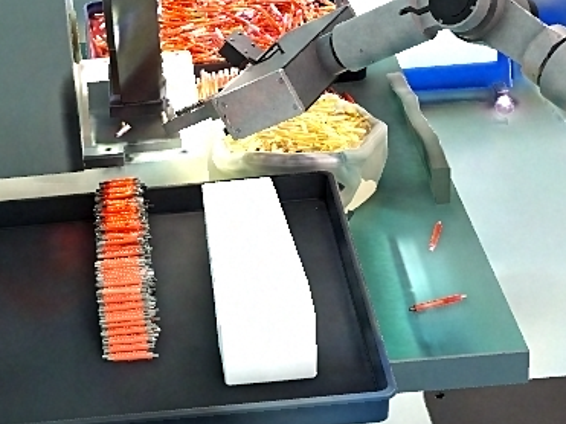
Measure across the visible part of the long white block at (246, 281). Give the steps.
True span ≈ 7.3 cm
Endpoints: (213, 285), (304, 275)
Span in pixels = √((304 - 213)² + (285 - 275)²) = 92 px
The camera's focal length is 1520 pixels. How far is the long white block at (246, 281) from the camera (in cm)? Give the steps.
Depth = focal length · true span / span in pixels = 1520 · 7.3 / 92 = 120.6 cm
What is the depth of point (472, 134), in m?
3.20
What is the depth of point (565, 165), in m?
3.06
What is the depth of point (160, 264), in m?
1.34
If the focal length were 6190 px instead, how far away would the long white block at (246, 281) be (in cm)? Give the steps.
Depth = focal length · true span / span in pixels = 6190 · 7.3 / 92 = 491.2 cm
